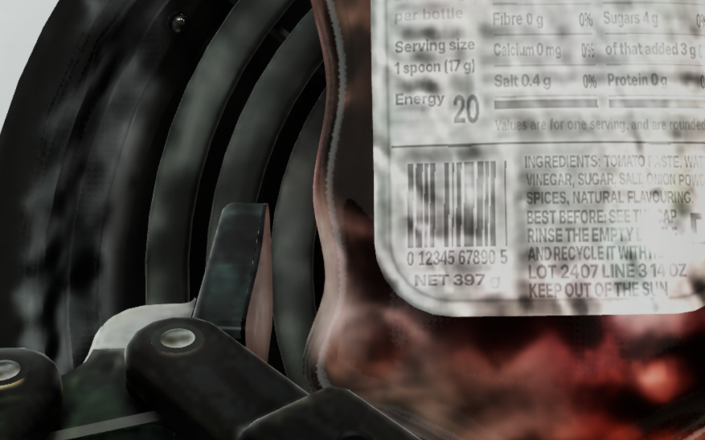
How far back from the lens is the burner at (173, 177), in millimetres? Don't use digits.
Two hundred one millimetres.

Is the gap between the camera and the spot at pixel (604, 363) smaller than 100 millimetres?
No.

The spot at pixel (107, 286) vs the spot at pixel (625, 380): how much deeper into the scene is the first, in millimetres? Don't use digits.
Sixty-six millimetres.

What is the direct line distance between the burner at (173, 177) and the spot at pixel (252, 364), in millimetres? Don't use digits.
Ninety-eight millimetres.

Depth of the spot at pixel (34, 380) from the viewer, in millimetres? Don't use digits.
One hundred six millimetres.

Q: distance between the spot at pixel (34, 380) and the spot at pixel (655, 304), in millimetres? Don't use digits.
Ninety-one millimetres.

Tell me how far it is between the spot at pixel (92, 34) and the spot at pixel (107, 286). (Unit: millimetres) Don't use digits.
Fifty-four millimetres.

